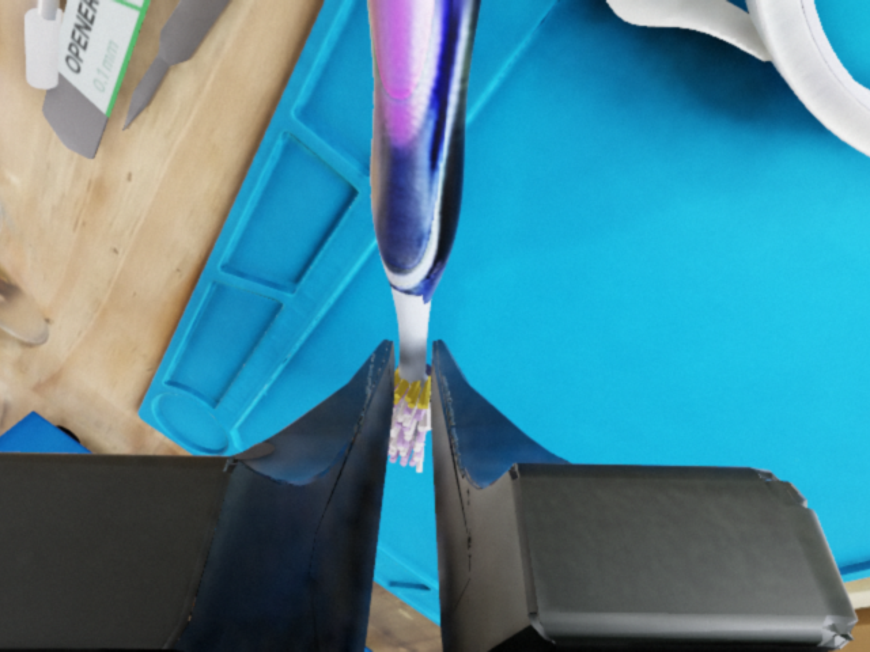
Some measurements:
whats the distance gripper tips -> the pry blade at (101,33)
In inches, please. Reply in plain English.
Around 4.8 inches to the pry blade at (101,33).
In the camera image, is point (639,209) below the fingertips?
No.
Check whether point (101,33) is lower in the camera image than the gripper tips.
No.
